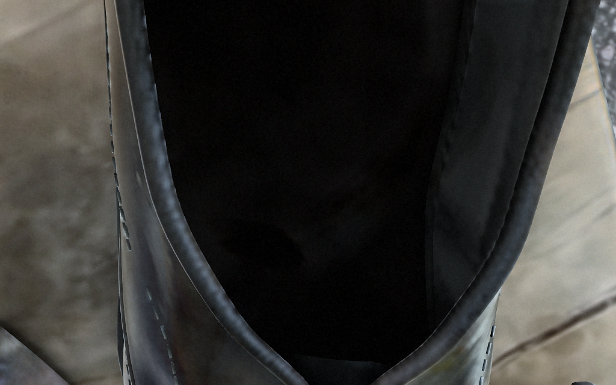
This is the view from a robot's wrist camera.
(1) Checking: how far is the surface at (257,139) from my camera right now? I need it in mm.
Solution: 151 mm
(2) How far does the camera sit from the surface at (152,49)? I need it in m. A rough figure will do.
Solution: 0.14 m
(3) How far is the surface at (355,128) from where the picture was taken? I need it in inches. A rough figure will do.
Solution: 6 in
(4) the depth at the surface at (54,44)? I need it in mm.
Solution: 159 mm
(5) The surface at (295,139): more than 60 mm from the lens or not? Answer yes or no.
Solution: yes
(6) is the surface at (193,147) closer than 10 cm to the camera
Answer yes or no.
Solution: no
